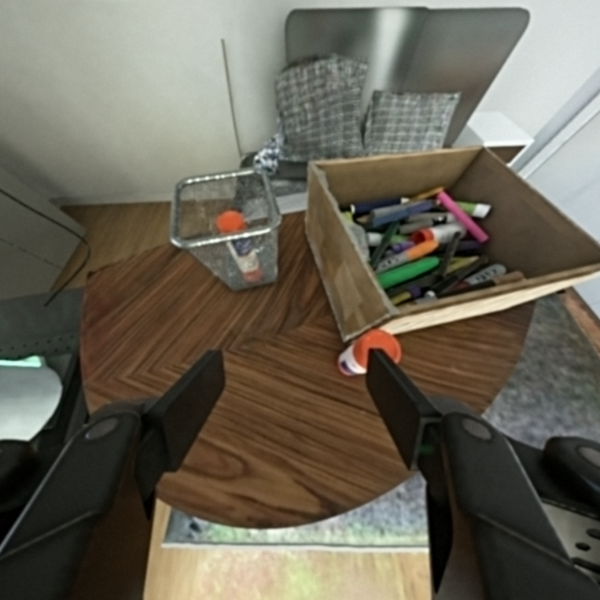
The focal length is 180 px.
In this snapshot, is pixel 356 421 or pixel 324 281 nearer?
pixel 356 421

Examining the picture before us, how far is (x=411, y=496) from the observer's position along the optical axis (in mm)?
543

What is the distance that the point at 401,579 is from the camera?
79.4 centimetres

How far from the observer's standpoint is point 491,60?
958mm

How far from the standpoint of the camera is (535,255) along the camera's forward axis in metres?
0.20

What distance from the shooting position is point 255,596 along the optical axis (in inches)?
30.46

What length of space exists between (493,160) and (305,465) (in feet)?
1.36

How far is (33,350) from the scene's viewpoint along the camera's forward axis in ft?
1.34

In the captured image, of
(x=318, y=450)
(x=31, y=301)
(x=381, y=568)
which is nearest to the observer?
(x=318, y=450)

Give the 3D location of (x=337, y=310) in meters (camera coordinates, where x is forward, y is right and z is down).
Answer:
(0.225, 0.047, 0.013)

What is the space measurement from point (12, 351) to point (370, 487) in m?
0.77

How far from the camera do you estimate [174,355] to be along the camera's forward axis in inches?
8.58

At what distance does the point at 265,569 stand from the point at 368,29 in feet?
8.45

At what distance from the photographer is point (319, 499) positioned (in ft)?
0.53

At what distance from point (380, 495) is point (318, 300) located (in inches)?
8.08

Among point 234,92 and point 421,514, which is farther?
point 234,92

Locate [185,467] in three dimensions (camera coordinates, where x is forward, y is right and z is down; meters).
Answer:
(0.173, -0.111, 0.163)
